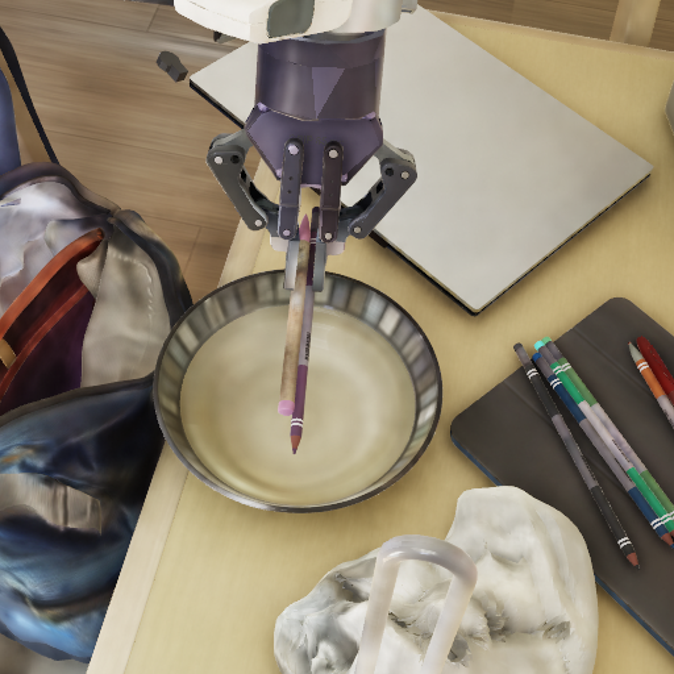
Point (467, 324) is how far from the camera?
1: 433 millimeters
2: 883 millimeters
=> 2
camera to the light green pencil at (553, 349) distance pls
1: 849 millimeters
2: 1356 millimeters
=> 1
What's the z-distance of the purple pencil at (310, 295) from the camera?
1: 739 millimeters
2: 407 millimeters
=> 1
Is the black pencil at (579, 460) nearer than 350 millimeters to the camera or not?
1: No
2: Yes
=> 1
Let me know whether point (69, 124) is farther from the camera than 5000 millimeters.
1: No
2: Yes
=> 1
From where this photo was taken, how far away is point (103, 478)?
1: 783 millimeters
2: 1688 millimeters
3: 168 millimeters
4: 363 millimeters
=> 1
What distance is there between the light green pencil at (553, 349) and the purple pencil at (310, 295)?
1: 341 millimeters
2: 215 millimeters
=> 2
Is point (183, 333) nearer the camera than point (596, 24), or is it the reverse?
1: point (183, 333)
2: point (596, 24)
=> 1
